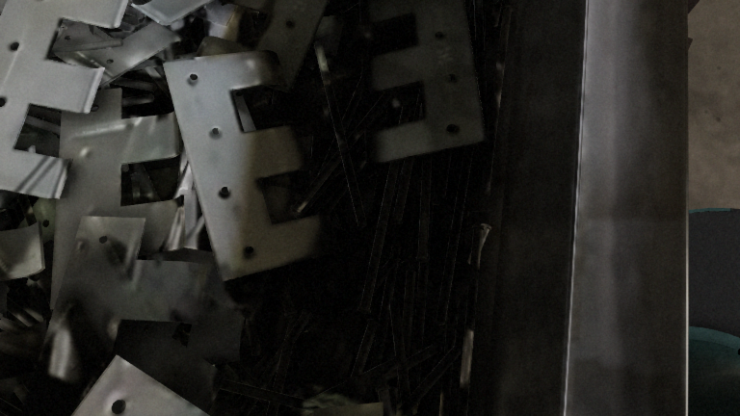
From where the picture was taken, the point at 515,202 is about 23.9 cm away.
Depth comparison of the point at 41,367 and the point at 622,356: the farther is the point at 41,367.
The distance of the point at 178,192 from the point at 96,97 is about 6.1 cm.
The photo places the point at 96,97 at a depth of 25.7 cm.
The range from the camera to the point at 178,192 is 24.2 cm.
